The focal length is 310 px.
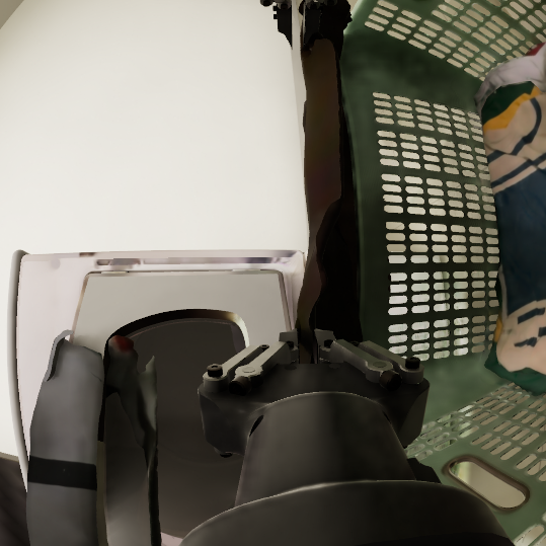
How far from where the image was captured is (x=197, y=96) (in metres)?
1.53

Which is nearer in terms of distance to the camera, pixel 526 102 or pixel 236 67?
pixel 526 102

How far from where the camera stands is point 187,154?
1.45 meters

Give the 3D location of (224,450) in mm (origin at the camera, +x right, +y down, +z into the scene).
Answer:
(-19, 67, 105)

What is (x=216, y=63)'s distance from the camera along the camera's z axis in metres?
1.61

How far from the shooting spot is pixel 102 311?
1.459ft

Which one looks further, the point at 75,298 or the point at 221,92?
the point at 221,92

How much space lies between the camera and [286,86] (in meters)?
1.64

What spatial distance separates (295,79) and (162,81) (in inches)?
31.51

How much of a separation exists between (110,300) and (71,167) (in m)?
1.33

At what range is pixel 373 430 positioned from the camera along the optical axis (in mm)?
68

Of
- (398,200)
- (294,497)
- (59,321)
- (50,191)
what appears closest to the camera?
(294,497)

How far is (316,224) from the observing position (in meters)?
0.22

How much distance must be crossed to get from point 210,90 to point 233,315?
157.6 cm

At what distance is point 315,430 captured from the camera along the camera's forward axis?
67 mm

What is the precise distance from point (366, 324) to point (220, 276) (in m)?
0.26

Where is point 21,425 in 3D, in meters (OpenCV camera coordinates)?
(-0.491, 0.291, 0.414)

